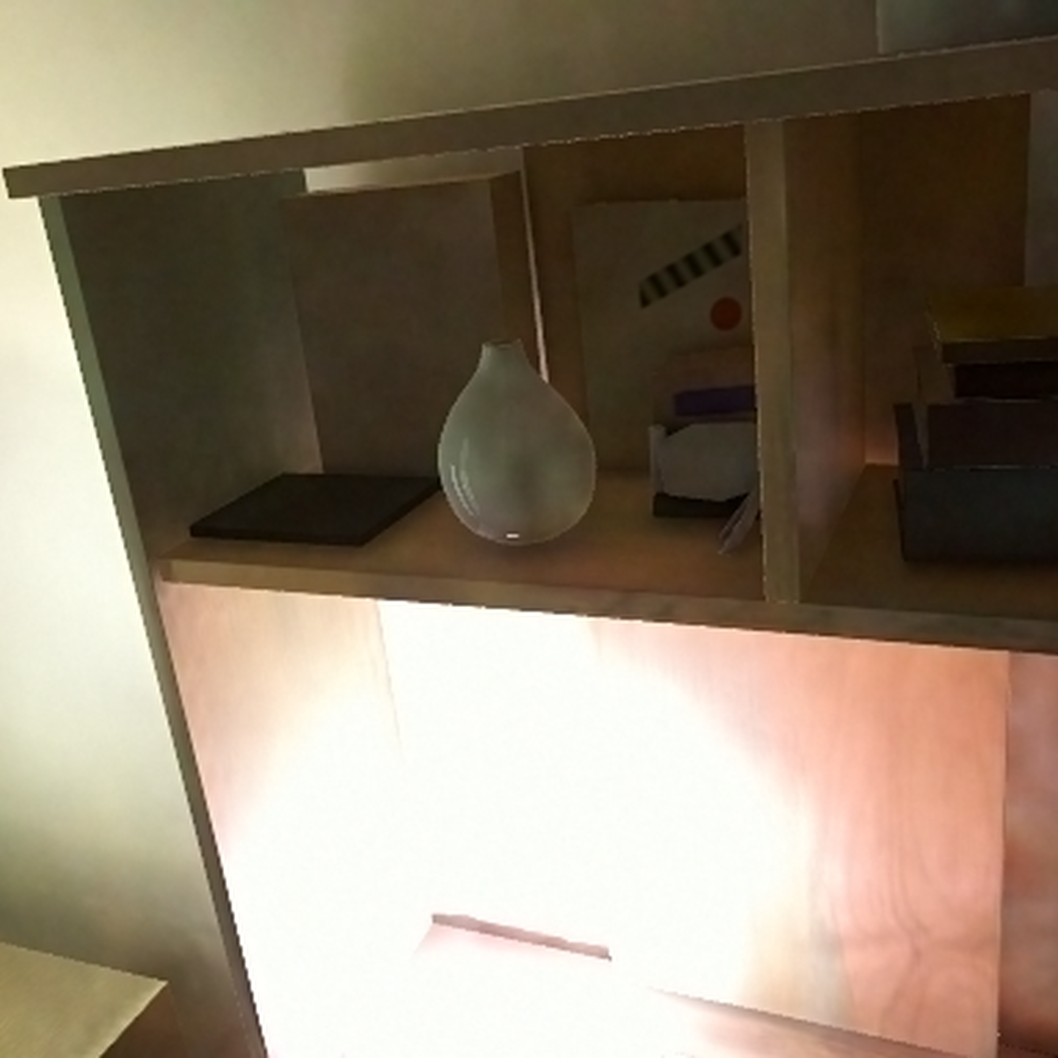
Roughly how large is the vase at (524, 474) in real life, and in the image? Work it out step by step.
True span ≈ 9.9 cm
Edge pixels: (462, 394), (567, 530)
Apparent span = sqrt((567 - 462)^2 + (530 - 394)^2) = 172 px
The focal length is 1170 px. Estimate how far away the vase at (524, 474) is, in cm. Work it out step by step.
Distance from the camera = focal length * true span / apparent span = 1170 * 9.9 / 172 = 67.3 cm
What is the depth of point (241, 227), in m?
0.802
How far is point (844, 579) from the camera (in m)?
0.589
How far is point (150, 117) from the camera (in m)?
0.944
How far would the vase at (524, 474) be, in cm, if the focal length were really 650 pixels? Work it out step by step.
Distance from the camera = focal length * true span / apparent span = 650 * 9.9 / 172 = 37.4 cm
